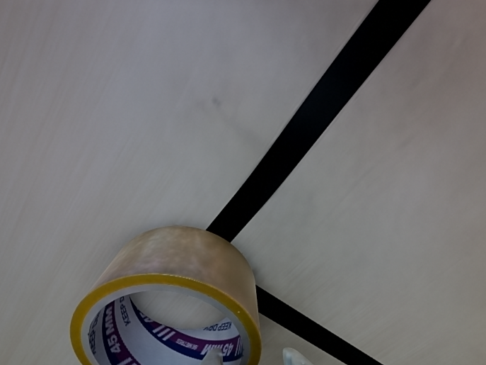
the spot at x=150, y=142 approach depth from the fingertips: 1.0 cm
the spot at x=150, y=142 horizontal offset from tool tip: 5.2 cm left
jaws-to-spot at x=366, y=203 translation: 6.6 cm right / 7.4 cm up / 2.0 cm forward
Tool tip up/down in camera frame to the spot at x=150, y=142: up
